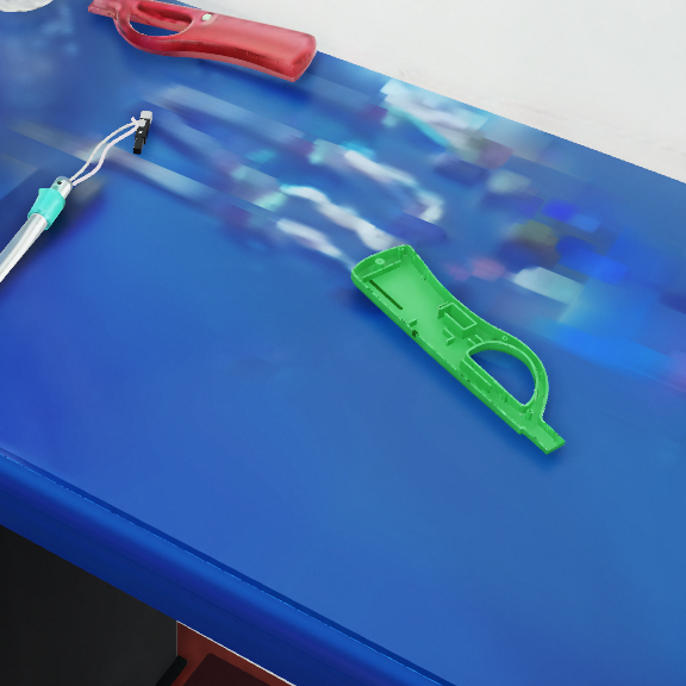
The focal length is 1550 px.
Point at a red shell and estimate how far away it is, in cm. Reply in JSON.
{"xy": [228, 35], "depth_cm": 97.5}
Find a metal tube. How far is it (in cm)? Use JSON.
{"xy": [36, 223], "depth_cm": 84.9}
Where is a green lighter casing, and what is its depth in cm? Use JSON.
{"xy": [430, 313], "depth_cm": 81.4}
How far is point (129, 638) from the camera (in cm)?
139.7
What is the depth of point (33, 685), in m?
1.255
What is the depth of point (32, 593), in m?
1.185
